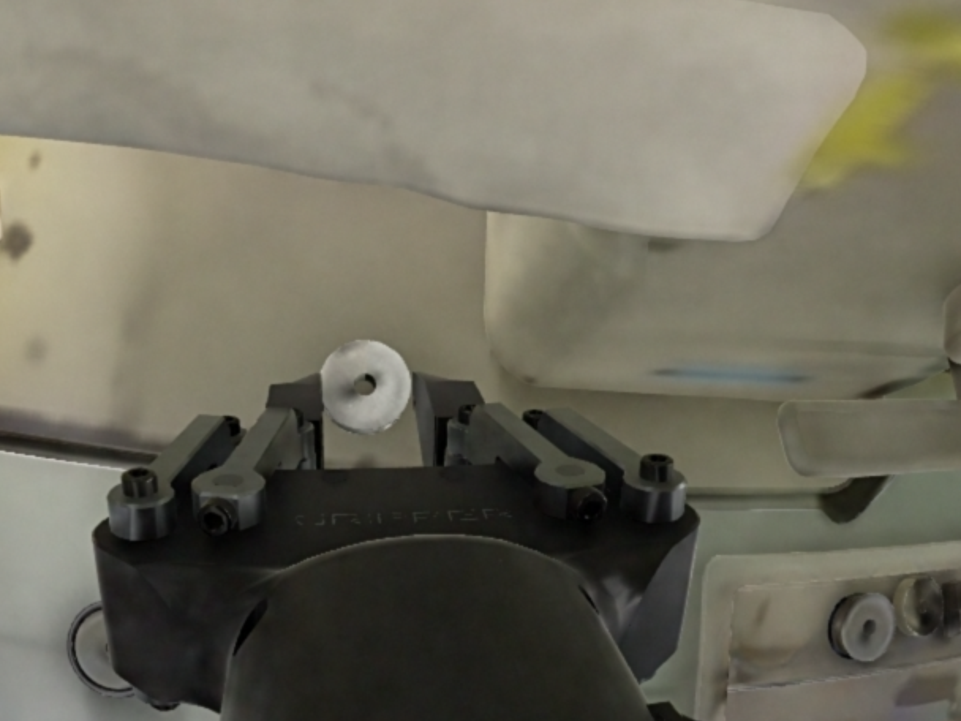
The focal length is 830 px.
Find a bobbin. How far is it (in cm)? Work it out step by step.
Position in the image: (364, 359)
Edge pixels: (365, 340), (365, 434)
Size in the image = 434 - 340 = 94 px
True size ≈ 2.7 cm
Depth = focal length · true size / size in the image = 830 · 2.7 / 94 = 23.8 cm
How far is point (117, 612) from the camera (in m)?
0.110
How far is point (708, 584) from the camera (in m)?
0.247
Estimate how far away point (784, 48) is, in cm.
8.7
